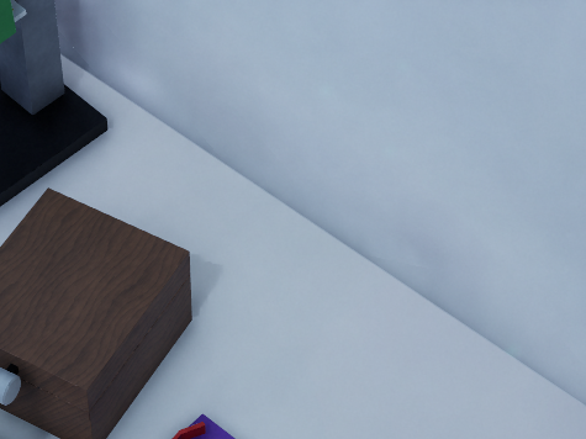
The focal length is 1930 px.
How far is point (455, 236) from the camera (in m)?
1.108
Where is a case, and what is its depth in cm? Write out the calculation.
Pixel: (51, 289)
Opposite edges: (2, 409), (134, 226)
Size in the image = √((134 - 2)² + (409 - 226)²) = 226 px
Real size ≈ 13.6 cm
Distance = focal length · real size / size in the image = 1930 · 13.6 / 226 = 116.1 cm
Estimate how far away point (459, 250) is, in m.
1.115
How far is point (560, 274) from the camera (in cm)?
105.9
